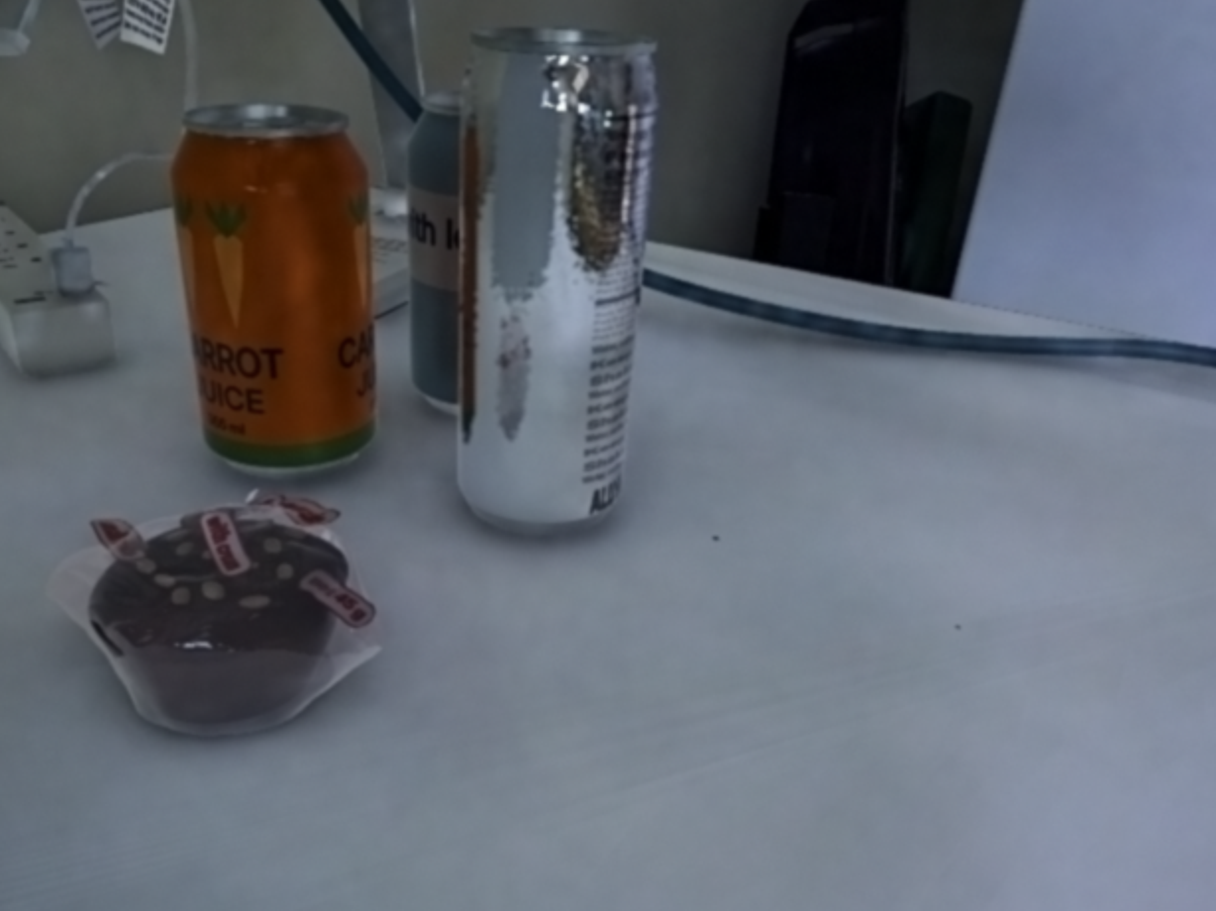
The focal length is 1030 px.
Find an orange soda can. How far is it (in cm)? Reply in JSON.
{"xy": [307, 202], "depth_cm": 32.7}
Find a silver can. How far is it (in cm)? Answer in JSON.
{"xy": [539, 272], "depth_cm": 30.1}
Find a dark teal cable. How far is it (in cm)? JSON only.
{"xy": [826, 321], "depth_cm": 52.9}
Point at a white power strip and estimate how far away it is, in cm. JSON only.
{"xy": [42, 278], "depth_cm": 48.0}
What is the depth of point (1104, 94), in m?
1.008
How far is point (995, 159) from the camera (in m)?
1.084
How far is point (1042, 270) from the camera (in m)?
1.099
